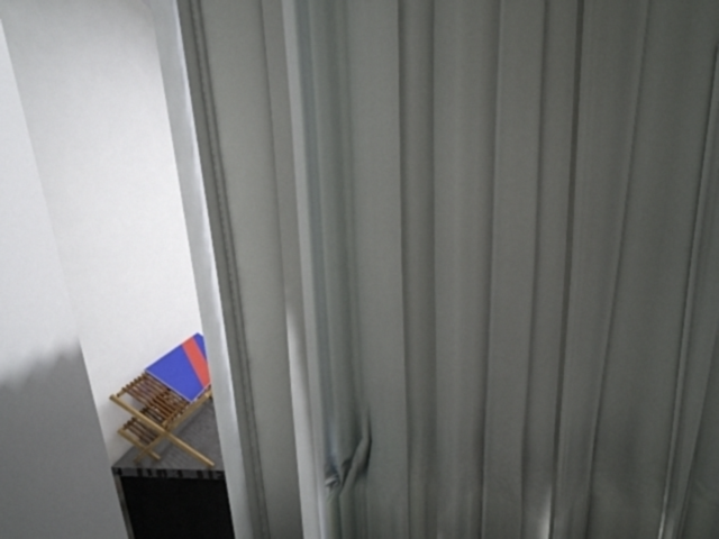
Estimate the distance between the camera and the dish rack seen at (170, 418). (Unit: cm) Leave out the unit. 123.6
camera to the curtain seen at (651, 245) distance pls
(Unit: cm) Leave out the unit. 83.2
Length of the straight line joining the curtain seen at (651, 245) and the dish rack seen at (170, 418)? (Unit: cm) Leave out the unit. 168.1
Out of pixel (348, 185) and pixel (144, 312), which one is the farther away? pixel (144, 312)
How far back from pixel (266, 357) is pixel (154, 345) along the optical axis? (Unit: cm) Leave out the unit. 49.3
Camera distance of pixel (652, 106)? (Unit: cm) Leave out the unit. 78.1
